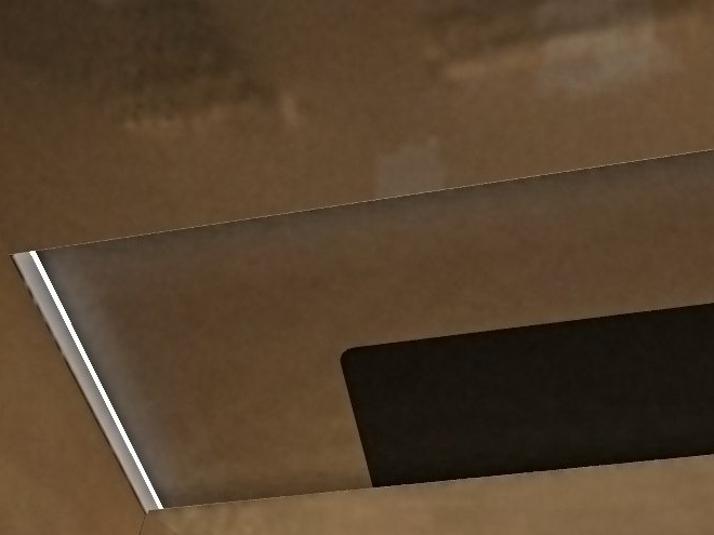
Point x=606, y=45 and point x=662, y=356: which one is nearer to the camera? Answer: point x=606, y=45
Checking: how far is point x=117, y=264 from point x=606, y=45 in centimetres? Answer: roughly 13.4 centimeters
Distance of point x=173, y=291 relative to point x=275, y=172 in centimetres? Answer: roughly 5.3 centimeters
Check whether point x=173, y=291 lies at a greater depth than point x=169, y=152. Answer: yes
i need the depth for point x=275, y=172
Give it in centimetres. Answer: roughly 19.7 centimeters
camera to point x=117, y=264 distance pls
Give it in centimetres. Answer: roughly 22.3 centimeters
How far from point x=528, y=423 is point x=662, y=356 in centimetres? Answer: roughly 4.4 centimeters
